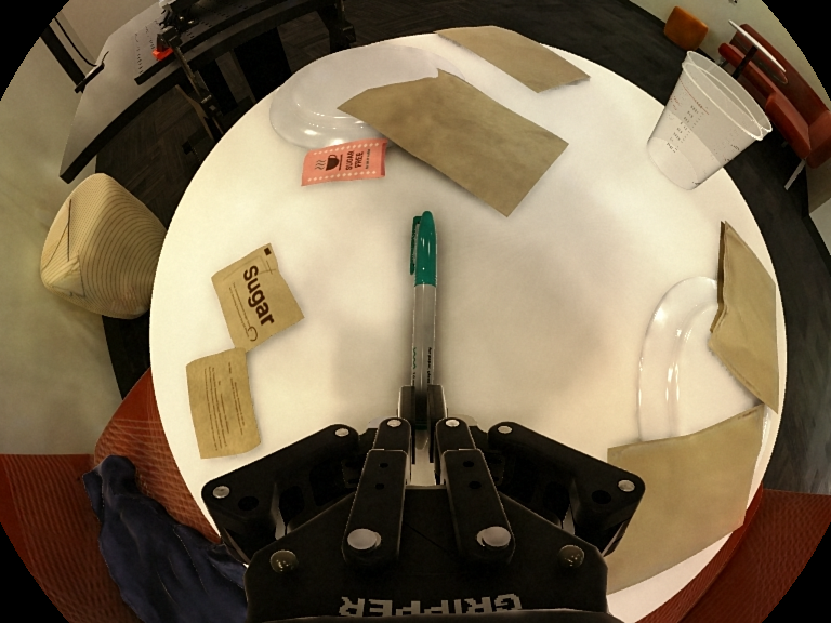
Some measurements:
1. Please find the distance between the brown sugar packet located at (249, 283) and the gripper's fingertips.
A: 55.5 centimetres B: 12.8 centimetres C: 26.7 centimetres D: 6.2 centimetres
B
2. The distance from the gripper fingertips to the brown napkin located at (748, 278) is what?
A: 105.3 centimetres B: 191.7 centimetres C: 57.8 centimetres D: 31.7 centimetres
D
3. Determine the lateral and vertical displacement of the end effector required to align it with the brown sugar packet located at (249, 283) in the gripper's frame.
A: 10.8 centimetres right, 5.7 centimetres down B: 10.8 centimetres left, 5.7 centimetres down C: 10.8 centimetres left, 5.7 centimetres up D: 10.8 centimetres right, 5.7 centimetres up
C
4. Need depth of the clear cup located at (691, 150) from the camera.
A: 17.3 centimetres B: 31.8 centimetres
A
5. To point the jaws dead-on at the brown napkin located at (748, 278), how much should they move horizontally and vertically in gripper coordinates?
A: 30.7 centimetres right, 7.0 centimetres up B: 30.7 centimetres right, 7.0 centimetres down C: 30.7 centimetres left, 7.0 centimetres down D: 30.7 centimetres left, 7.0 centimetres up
A
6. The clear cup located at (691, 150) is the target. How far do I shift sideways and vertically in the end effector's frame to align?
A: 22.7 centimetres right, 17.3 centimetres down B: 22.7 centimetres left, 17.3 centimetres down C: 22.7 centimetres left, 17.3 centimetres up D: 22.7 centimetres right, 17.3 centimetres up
D
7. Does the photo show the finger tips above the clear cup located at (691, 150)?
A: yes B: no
B
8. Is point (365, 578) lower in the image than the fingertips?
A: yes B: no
A
